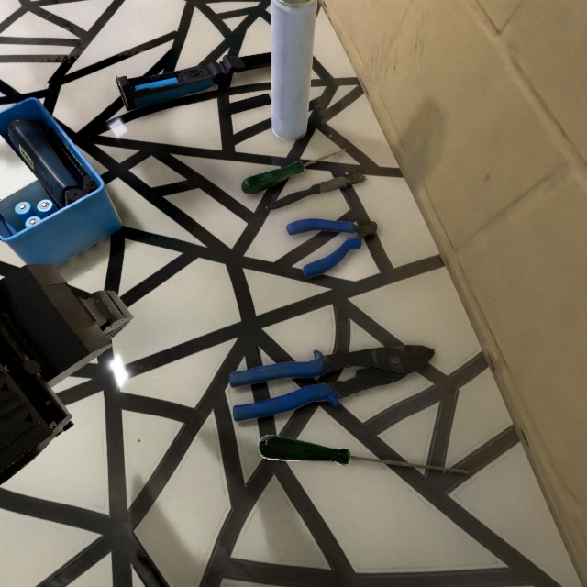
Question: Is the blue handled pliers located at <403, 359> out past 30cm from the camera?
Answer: yes

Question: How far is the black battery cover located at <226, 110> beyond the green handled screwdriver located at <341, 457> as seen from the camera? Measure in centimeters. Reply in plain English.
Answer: With the green handled screwdriver located at <341, 457> set to zero depth, the black battery cover located at <226, 110> sits at 23.1cm.

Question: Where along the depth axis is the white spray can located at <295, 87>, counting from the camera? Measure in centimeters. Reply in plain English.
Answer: Measured from the camera, the white spray can located at <295, 87> is 63.5cm away.

